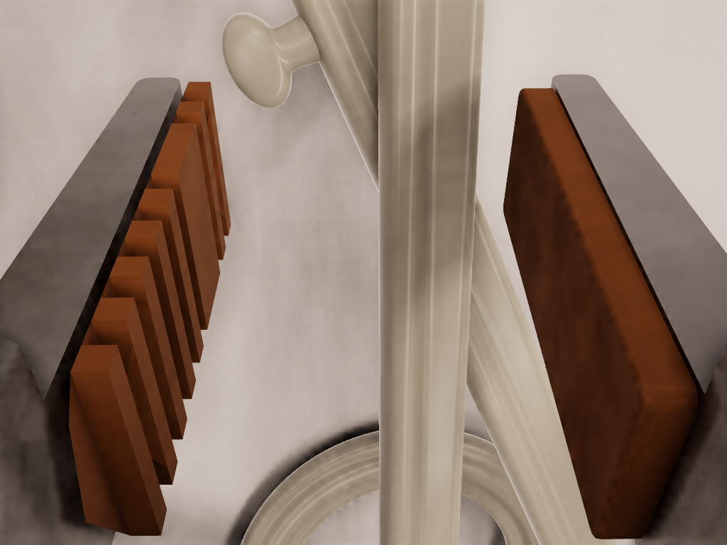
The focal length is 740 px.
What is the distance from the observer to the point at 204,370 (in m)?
0.124

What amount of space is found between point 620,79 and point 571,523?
0.070 metres

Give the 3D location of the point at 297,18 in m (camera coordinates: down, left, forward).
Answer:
(-0.027, 0.007, 0.077)

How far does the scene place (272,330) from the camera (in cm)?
12.4

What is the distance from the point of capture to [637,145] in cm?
5.9

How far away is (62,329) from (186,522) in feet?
0.337

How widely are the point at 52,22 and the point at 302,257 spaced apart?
0.049 metres

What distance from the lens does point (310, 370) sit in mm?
128

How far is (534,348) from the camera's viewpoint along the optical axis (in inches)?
3.69

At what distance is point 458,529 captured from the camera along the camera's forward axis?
0.313 ft

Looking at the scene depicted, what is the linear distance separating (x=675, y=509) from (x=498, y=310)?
4.9 cm

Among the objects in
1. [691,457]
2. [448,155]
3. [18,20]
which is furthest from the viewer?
[18,20]

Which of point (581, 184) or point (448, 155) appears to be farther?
point (448, 155)

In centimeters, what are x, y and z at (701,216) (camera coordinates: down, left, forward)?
(-1.0, -6.0, 13.2)

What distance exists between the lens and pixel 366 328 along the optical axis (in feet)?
0.416

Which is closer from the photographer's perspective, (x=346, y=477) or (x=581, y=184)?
(x=581, y=184)

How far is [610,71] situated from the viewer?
0.388 feet
